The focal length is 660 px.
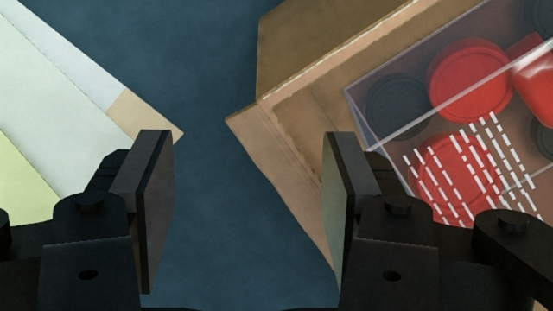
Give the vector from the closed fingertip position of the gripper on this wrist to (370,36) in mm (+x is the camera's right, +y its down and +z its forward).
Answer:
(30, -34, 7)

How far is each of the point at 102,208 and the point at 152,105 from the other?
0.581 ft

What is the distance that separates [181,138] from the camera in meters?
0.291

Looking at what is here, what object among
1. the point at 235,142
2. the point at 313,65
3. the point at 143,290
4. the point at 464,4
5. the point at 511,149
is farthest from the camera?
the point at 235,142

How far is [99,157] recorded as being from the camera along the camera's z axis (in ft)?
0.956

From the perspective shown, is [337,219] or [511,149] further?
[511,149]

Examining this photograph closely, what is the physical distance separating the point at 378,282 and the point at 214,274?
24.1cm

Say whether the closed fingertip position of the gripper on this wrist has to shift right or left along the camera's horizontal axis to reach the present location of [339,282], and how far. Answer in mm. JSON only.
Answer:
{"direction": "right", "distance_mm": 19}

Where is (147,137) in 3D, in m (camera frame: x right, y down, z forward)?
(-0.029, -0.004, 0.146)

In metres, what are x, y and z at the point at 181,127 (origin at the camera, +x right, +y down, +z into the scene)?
(-0.041, -0.012, 0.289)

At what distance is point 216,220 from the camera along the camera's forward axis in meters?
0.307

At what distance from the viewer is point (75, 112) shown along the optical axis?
28.3 cm

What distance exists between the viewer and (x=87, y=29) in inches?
10.72

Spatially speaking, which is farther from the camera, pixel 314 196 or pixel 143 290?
pixel 314 196

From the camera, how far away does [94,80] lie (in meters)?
0.279

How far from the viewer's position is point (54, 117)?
0.931ft

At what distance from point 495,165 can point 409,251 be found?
0.134 metres

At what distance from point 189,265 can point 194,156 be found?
56 mm

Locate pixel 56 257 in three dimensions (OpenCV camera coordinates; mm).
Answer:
(-29, 14, 88)

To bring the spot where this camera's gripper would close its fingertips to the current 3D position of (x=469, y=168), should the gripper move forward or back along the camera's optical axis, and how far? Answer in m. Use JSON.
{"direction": "forward", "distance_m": 0.060}

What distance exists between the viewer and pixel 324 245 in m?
0.185

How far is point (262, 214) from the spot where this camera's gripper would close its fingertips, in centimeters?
15.3

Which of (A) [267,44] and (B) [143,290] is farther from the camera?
(A) [267,44]

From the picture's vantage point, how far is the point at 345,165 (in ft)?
0.441

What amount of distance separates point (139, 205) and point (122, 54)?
16.8 centimetres

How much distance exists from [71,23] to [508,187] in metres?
0.182

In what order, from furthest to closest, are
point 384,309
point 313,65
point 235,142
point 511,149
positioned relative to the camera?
point 235,142
point 511,149
point 313,65
point 384,309
